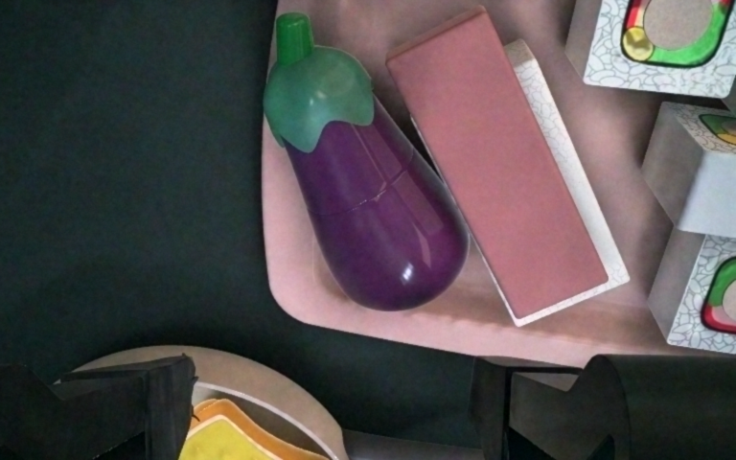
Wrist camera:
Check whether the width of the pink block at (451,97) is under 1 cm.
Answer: nope
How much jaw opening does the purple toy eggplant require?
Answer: 2.9 cm
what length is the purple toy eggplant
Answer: 7.9 cm
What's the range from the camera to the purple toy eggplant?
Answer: 20.7 cm
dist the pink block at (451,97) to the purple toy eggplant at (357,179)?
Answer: 2.9 cm
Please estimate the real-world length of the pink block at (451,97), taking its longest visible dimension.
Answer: 7.6 cm
